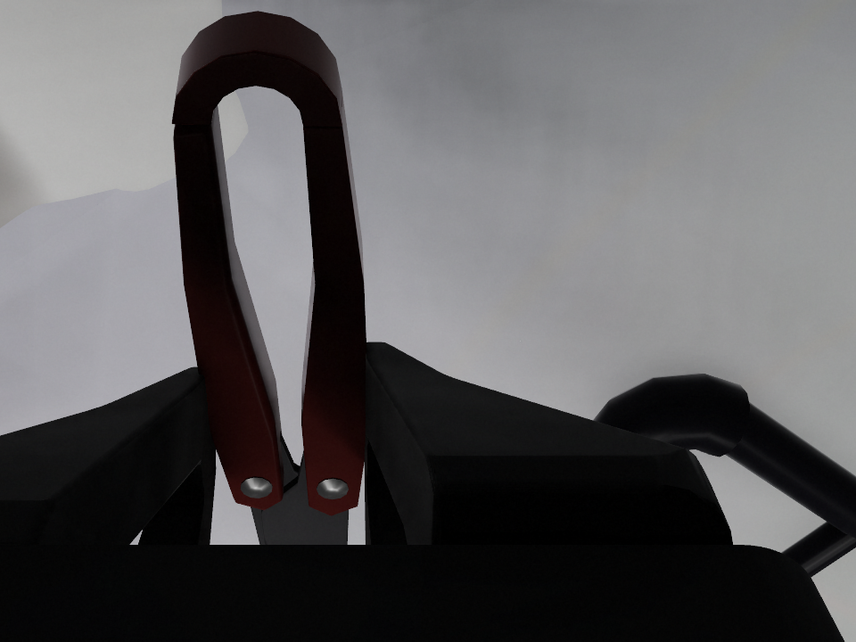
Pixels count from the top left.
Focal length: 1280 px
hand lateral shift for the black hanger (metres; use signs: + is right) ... 0.072
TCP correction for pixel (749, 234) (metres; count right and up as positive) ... 0.074, 0.001
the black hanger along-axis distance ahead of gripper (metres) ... 0.038
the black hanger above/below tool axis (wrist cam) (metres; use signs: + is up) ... -0.027
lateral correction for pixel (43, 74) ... left
